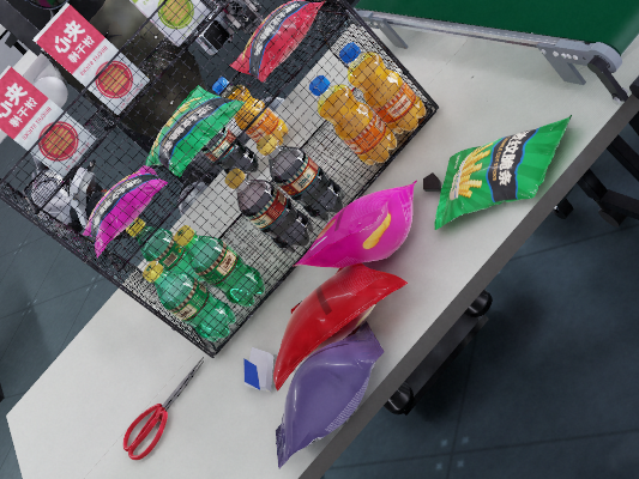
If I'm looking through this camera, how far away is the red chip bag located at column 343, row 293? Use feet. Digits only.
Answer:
3.8
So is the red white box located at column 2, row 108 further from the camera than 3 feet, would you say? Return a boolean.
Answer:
true
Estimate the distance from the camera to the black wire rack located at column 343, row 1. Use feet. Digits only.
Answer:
4.3
